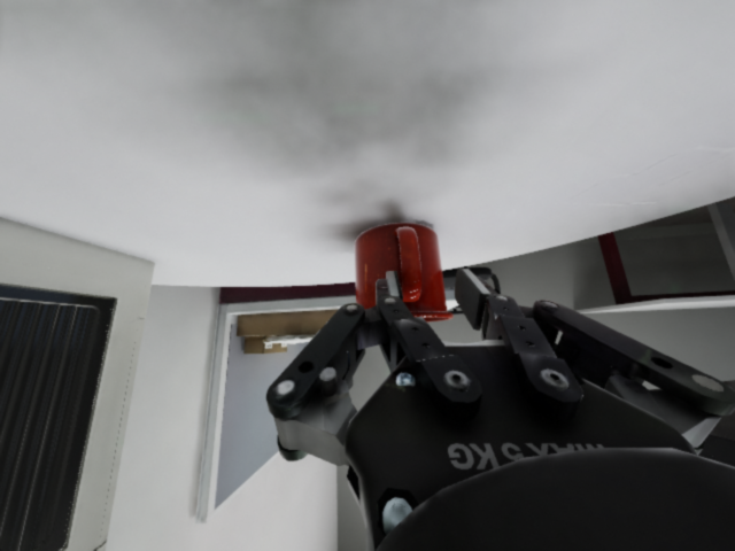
- For this image, determine the depth of point 271,525. Tell me briefly.
- About 41.8 inches from the camera.
- For this image, determine the depth of point 474,103. Tell me briefly.
- About 4.2 inches from the camera.
- For this image, determine the depth of point 484,215. Tell me briefly.
- About 8.2 inches from the camera.
